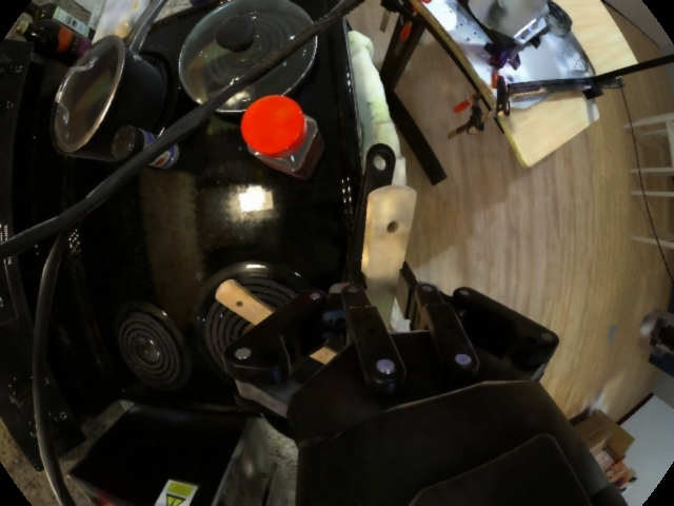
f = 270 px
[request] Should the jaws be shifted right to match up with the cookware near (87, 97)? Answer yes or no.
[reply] no
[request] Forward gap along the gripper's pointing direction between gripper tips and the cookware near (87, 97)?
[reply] roughly 9.9 centimetres
